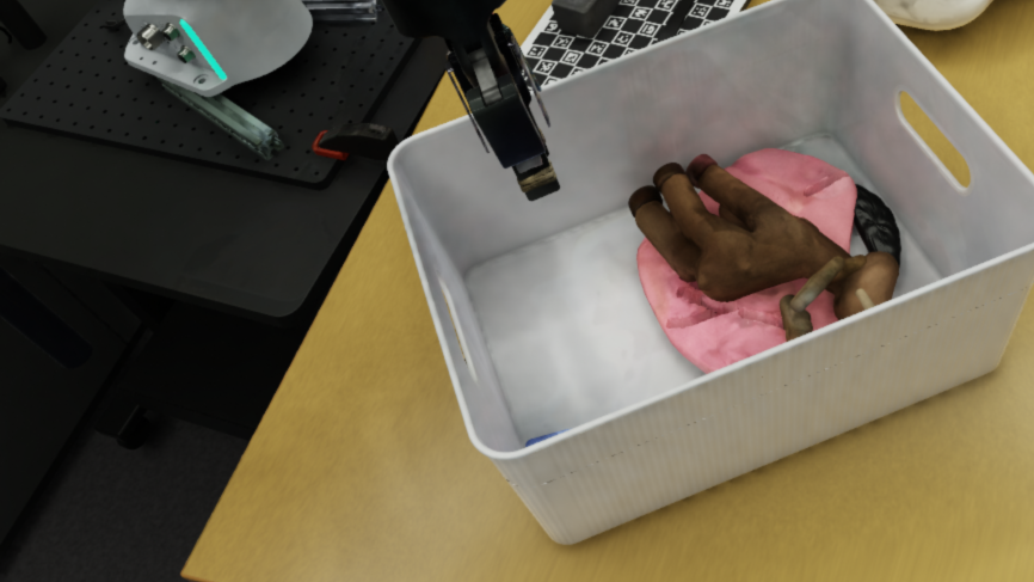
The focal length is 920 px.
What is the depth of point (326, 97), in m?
1.031
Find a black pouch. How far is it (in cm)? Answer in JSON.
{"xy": [878, 214], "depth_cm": 75.3}
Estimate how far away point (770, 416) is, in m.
0.599
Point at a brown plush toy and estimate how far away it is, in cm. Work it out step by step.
Position in the image: (739, 252)
Opposite edges: (732, 301), (782, 208)
Size in the image = √((782 − 732)² + (301 − 208)²) = 106 px
Actual size ≈ 8.1 cm
Depth = focal length × actual size ÷ size in the image = 920 × 8.1 ÷ 106 = 70.3 cm
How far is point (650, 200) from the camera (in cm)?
75.5
